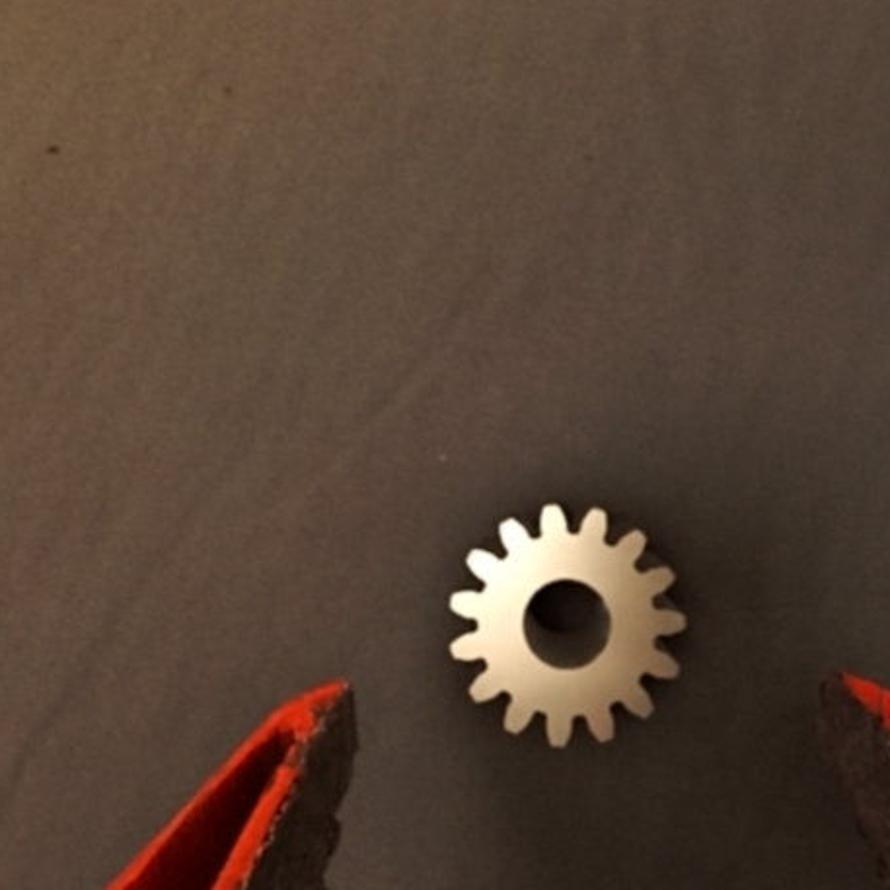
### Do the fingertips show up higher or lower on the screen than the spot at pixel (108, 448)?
lower

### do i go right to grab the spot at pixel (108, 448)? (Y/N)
N

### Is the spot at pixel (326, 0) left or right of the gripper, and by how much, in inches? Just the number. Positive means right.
-2.3

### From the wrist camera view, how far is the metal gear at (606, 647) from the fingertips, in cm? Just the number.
2.6

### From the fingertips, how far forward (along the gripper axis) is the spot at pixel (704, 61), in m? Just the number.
0.092

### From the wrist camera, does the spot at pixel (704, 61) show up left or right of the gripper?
right

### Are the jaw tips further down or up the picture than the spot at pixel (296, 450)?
down

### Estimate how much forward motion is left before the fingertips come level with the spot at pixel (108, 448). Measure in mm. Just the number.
63

